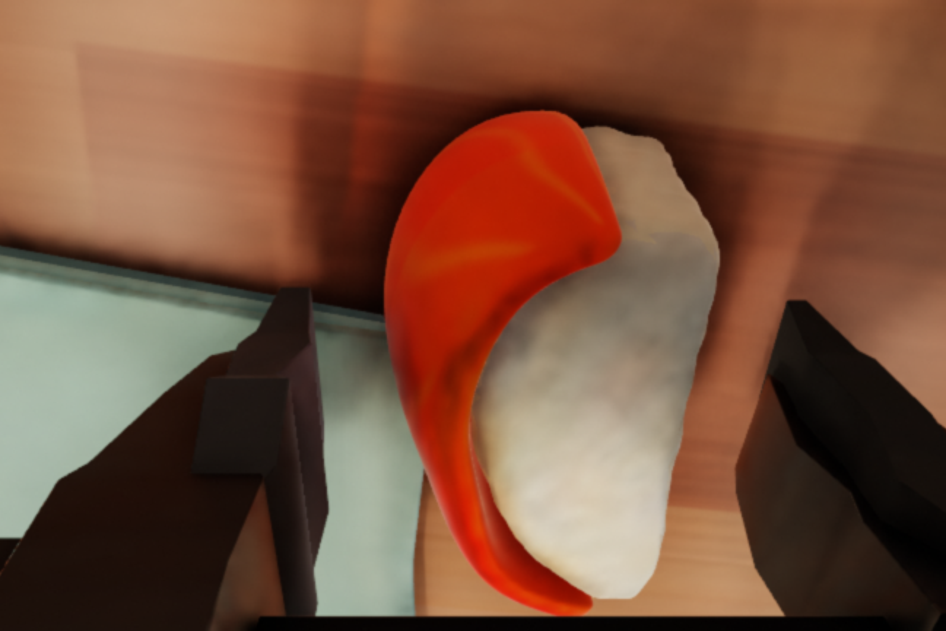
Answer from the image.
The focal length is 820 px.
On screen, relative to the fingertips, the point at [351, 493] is lower.
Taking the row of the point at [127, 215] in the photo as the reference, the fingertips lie below it.
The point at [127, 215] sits 5.1 centimeters from the gripper's fingertips.
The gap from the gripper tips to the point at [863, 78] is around 4.8 centimeters.
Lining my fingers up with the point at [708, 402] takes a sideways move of 2.6 centimeters to the right.
